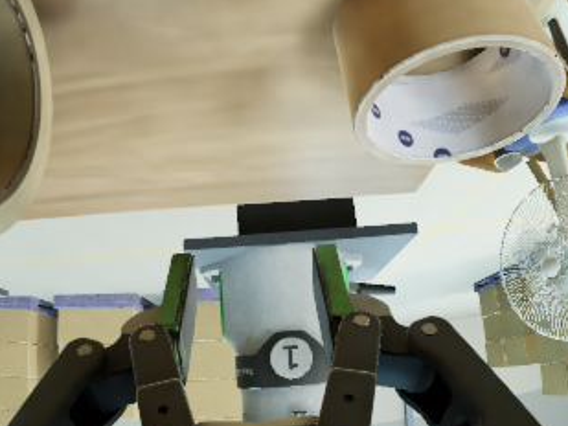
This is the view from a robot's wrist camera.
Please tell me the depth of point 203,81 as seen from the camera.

19.5 cm

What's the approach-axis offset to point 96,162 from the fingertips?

11.8 cm

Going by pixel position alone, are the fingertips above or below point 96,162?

Below

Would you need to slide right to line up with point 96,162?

No

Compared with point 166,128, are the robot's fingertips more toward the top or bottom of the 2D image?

Bottom

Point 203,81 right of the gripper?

No

